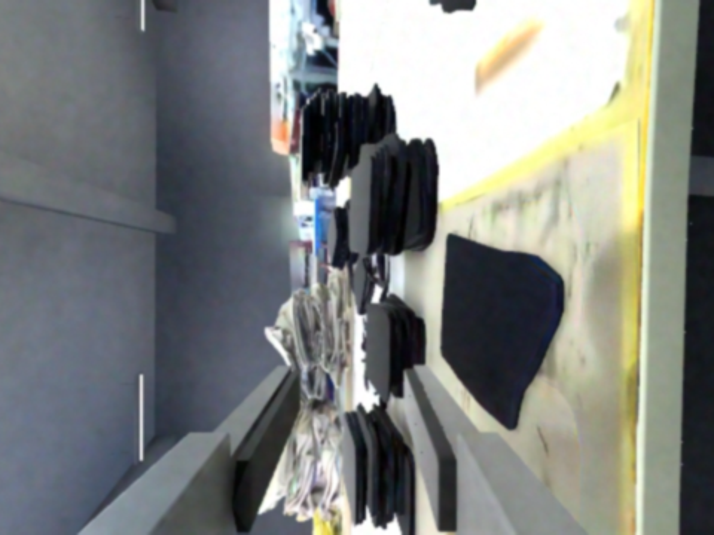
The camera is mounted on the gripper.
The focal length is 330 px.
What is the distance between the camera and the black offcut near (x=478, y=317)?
29.4 centimeters
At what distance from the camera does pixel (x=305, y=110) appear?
51.9 centimeters
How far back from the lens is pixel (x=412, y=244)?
43.1 centimeters
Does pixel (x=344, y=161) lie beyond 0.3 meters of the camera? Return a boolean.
true
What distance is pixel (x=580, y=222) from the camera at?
19.3 centimeters
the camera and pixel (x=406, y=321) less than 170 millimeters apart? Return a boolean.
false
